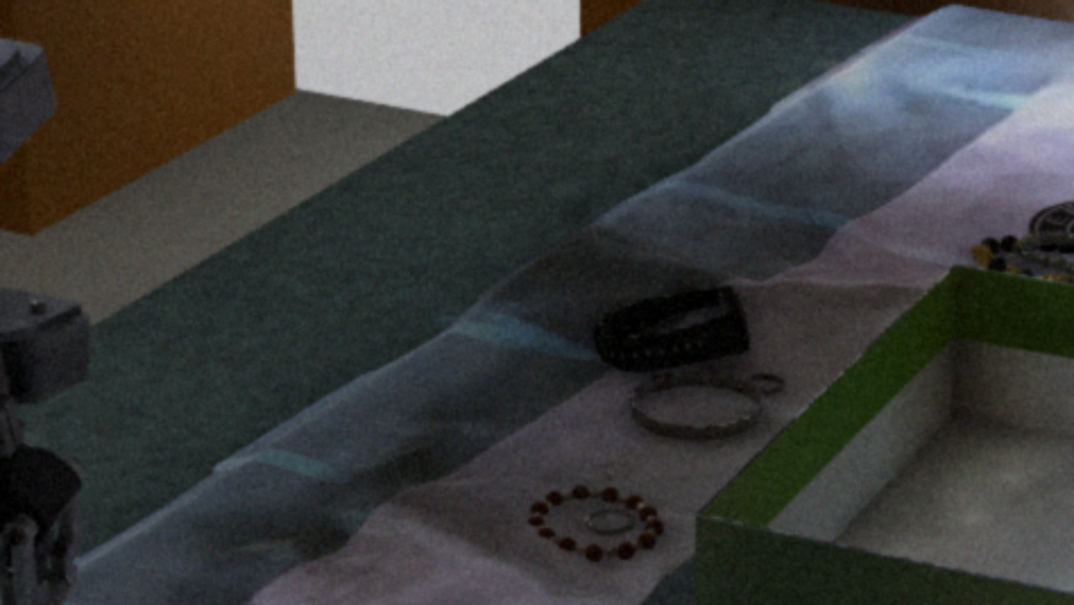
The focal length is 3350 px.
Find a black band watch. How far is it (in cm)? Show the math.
Location: (621, 354)
Opposite edges: (596, 346), (745, 316)
Apparent size = sqrt((745 - 596)**2 + (346 - 316)**2) = 152 px
Physical size ~ 6.9 cm
Distance = focal length * physical size / apparent size = 3350 * 6.9 / 152 = 152.1 cm
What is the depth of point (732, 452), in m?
1.454
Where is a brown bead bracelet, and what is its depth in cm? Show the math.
Location: (535, 510)
Opposite edges: (527, 519), (663, 528)
Apparent size = sqrt((663 - 527)**2 + (528 - 519)**2) = 136 px
Physical size ~ 5.6 cm
Distance = focal length * physical size / apparent size = 3350 * 5.6 / 136 = 137.9 cm
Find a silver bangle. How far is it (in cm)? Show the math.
Location: (646, 422)
Opposite edges: (630, 405), (765, 405)
Apparent size = 765 - 630 = 135 px
Physical size ~ 6.1 cm
Distance = focal length * physical size / apparent size = 3350 * 6.1 / 135 = 151.4 cm
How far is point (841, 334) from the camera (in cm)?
154.4
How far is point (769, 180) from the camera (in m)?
1.743
